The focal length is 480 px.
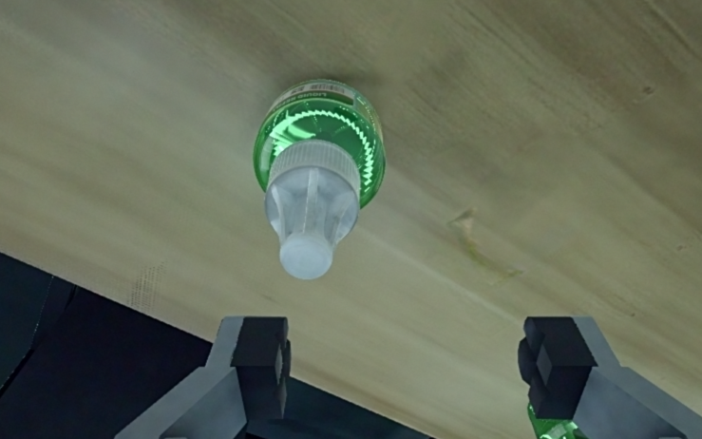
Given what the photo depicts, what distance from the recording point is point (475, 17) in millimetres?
164

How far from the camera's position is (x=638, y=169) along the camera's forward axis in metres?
0.194

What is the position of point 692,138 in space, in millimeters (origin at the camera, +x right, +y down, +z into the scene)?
(135, -32, 186)

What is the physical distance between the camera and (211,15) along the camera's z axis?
0.541 feet

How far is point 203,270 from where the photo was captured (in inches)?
8.80

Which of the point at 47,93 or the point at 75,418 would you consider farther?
the point at 75,418

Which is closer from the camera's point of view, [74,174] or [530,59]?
[530,59]

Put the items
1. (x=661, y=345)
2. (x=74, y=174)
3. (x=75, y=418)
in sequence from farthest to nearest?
(x=75, y=418)
(x=661, y=345)
(x=74, y=174)

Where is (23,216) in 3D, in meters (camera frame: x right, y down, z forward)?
(-0.139, -0.001, 0.209)

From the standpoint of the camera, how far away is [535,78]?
0.572ft

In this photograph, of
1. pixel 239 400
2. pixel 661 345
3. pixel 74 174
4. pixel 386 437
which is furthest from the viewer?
pixel 386 437

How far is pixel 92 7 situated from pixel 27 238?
0.358 ft

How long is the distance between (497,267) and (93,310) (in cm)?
27.0

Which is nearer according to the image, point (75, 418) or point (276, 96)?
point (276, 96)

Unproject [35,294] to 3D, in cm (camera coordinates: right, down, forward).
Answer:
(-73.3, 17.4, 113.7)

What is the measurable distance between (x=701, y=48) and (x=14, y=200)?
272 mm

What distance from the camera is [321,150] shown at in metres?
0.141

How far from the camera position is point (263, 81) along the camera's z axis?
176 mm

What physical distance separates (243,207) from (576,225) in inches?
5.69

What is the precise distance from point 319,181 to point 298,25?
0.065m

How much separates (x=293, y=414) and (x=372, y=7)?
137.5 centimetres

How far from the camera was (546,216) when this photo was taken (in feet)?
0.675

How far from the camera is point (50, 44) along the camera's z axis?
0.560 feet
